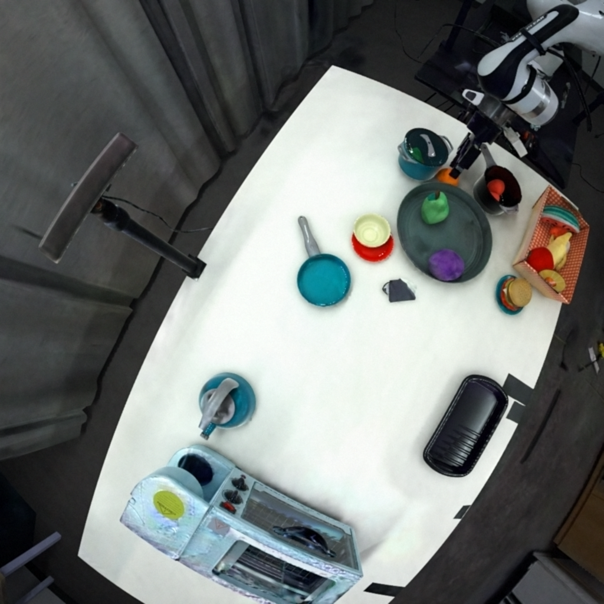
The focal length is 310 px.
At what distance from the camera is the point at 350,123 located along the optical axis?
27.90 inches

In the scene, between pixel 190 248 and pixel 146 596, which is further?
pixel 190 248

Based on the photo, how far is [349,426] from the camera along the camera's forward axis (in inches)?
24.61

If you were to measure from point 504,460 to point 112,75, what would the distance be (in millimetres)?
2390

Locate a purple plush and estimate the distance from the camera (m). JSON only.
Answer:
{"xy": [437, 263], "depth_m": 0.596}

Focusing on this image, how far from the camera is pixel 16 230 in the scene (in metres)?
0.57

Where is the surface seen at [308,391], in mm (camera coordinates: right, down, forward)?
(15, 192, 637)

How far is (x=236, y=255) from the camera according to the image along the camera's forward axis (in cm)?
67.6

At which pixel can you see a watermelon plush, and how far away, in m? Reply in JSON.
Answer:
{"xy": [569, 222], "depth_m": 0.563}

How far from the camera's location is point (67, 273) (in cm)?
85.2

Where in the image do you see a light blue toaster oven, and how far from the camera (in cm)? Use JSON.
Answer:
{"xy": [279, 532], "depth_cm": 42.2}

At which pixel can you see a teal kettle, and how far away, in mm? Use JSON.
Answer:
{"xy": [241, 393], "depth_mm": 591}

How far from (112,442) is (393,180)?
0.98m

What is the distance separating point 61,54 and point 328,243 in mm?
869

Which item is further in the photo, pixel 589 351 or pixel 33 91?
pixel 589 351

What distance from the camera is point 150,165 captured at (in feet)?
3.35

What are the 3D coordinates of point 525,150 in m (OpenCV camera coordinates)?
(0.478, -0.324, 0.474)

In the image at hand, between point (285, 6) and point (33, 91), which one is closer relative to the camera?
point (33, 91)

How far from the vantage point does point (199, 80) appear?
3.046 ft

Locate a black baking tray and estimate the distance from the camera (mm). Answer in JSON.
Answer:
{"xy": [455, 427], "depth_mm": 612}

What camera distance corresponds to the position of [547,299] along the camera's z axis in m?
0.64

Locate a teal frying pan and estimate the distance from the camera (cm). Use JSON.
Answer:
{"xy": [321, 277], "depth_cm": 66.0}

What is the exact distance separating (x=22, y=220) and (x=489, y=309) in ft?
4.13
